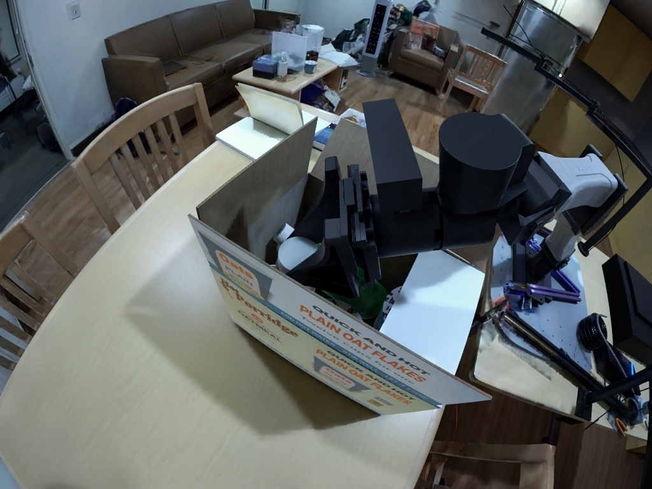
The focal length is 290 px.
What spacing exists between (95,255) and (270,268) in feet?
1.720

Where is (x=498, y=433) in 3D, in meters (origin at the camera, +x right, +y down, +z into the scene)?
(0.855, 0.938, 1.016)

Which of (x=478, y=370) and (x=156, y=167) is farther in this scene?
(x=156, y=167)

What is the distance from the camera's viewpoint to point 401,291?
1.074 feet

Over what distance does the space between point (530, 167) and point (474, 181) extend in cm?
12.3

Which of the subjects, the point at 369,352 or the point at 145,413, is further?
the point at 145,413

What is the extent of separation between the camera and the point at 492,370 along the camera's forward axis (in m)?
0.495

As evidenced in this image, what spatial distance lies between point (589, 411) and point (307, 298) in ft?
2.789

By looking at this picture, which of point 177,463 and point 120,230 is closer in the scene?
point 177,463

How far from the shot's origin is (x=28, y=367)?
30.1 centimetres

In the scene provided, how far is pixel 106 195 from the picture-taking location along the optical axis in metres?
1.479

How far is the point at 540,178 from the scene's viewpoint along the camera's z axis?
0.206 meters

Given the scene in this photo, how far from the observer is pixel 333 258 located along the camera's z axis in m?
0.225

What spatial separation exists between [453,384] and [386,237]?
4.98 inches

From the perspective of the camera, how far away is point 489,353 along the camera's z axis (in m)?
0.517

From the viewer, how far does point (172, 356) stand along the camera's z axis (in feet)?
1.311

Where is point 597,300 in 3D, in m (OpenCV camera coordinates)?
(0.935, 0.192, 0.652)
